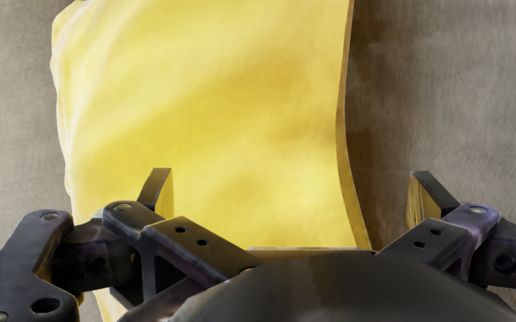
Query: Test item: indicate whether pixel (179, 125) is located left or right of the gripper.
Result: left
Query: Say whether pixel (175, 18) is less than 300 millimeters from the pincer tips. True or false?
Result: true
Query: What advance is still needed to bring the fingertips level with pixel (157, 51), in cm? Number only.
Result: 9.1
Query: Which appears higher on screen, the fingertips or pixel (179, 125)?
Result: pixel (179, 125)
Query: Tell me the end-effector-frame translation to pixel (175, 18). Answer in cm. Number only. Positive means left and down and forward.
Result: [+5.4, -5.7, +8.9]
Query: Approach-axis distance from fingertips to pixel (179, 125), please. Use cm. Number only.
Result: 6.4
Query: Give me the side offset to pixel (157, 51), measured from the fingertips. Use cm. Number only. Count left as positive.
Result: +6.5
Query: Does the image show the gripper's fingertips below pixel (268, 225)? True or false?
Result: false
